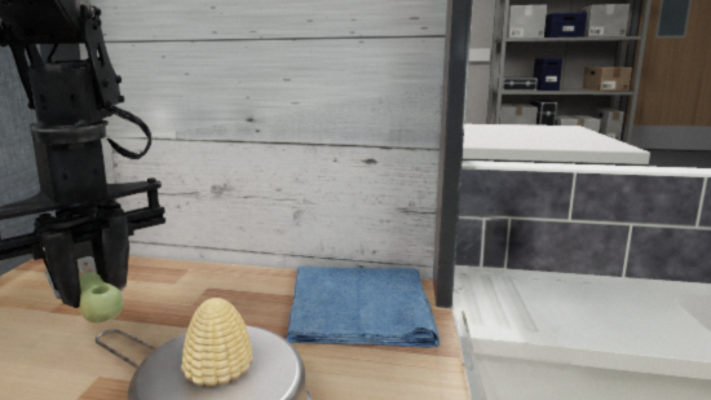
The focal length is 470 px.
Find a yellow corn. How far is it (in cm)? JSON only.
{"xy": [212, 333], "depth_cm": 23.4}
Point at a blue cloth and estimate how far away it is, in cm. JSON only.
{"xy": [321, 307], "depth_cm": 35.3}
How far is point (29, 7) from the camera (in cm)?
22.8
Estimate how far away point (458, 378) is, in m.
0.284
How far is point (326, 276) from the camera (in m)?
0.404
